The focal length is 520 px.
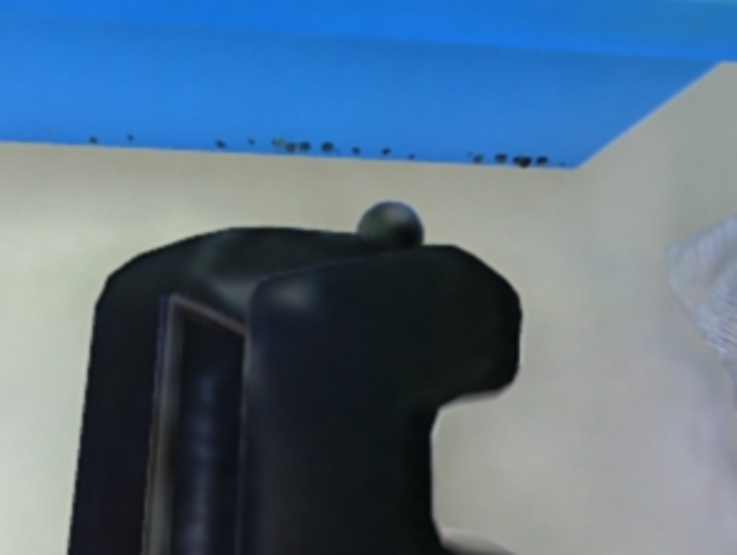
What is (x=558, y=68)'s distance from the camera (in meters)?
0.092

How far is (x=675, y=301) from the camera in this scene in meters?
0.122

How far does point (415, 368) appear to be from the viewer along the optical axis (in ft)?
0.199

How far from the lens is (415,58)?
0.087 m

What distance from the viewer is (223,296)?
0.068 meters

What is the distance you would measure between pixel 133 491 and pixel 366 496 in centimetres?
2.9

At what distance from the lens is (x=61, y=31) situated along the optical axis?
0.246ft

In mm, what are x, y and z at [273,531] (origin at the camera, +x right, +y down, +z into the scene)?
(-11, 28, 53)

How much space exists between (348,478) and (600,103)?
8.2cm

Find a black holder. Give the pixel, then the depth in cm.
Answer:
[253,391], 5.9 cm

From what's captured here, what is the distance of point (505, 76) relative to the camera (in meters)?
0.093

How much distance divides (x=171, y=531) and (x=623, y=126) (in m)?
0.107

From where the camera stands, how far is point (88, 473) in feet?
0.194

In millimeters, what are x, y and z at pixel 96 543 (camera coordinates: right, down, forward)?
(-34, 33, 57)
